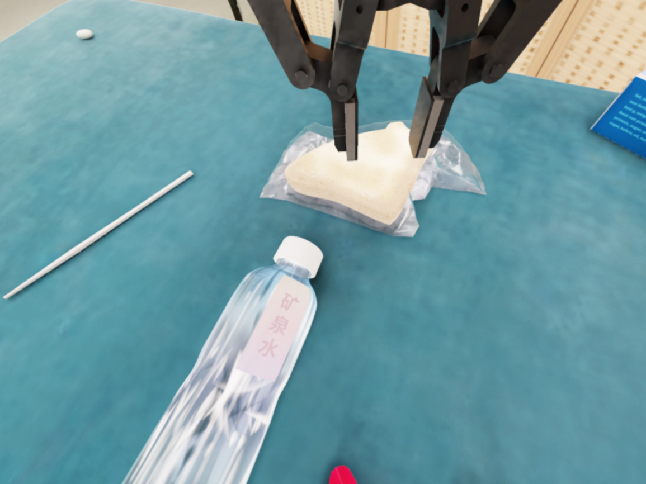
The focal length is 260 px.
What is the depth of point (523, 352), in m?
0.180
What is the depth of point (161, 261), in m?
0.221
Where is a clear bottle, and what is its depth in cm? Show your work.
Pixel: (215, 415)
Opposite edges: (178, 390), (263, 440)
Apparent size = sqrt((263 - 178)**2 + (440 - 390)**2) = 99 px
Real size ~ 5.1 cm
Distance from the camera = focal length * real size / apparent size = 260 * 5.1 / 99 = 13.4 cm
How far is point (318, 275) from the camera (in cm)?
20.9
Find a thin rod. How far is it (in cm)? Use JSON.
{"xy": [56, 263], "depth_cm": 22.0}
